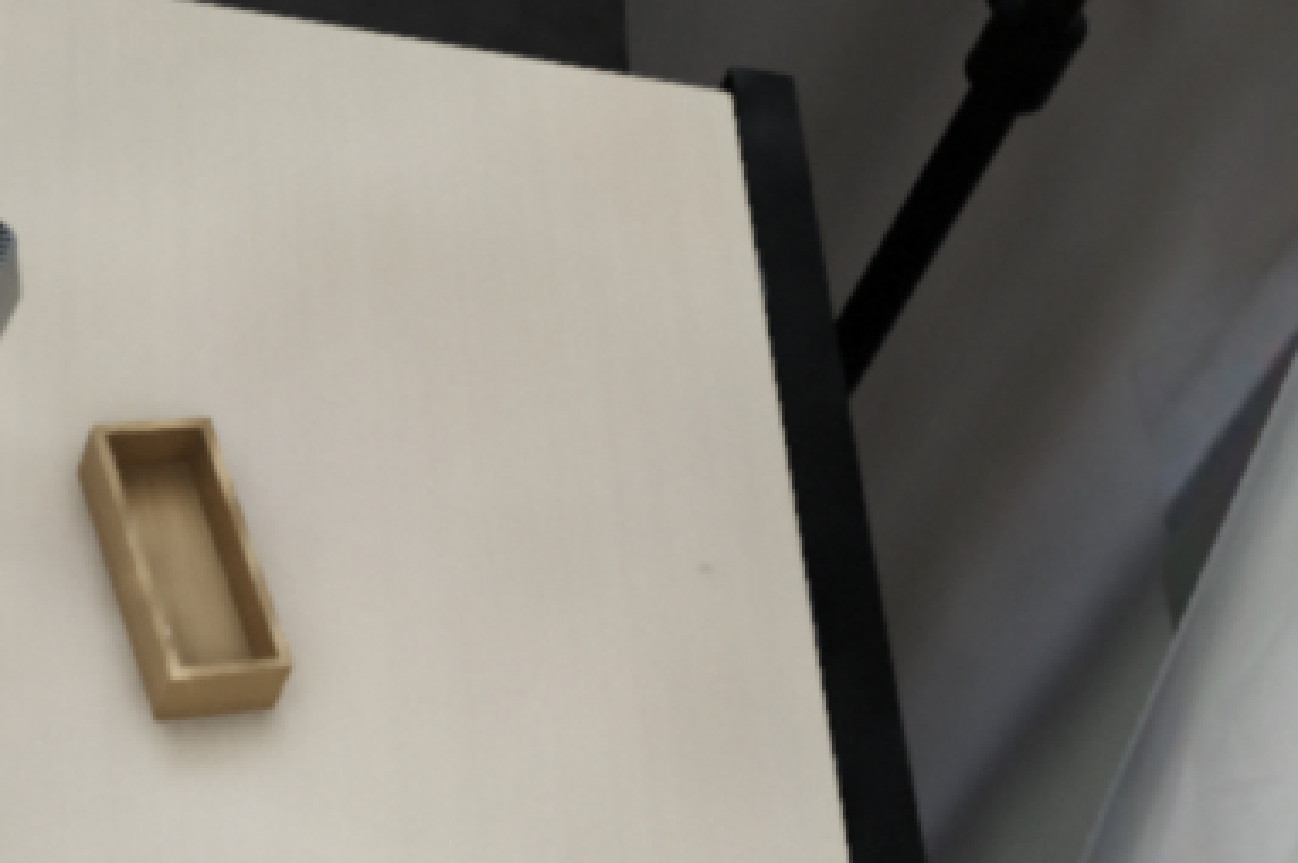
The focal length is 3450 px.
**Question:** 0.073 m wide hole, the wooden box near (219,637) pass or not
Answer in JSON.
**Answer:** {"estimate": true}

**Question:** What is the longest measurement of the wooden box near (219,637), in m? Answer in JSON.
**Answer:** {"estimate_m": 0.12}

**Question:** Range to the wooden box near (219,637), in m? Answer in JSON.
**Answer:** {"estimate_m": 1.29}

